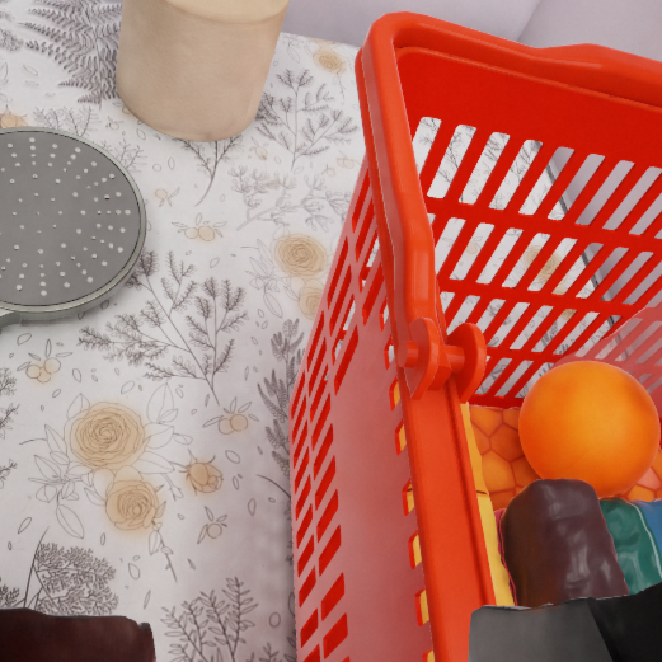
- the depth at pixel (132, 555) in millimeters?
- 383 millimetres.
- the depth at pixel (436, 501) in millimeters?
- 178 millimetres.
- the depth at the red shopping basket seen at (642, 103) in millimeters?
- 306 millimetres.
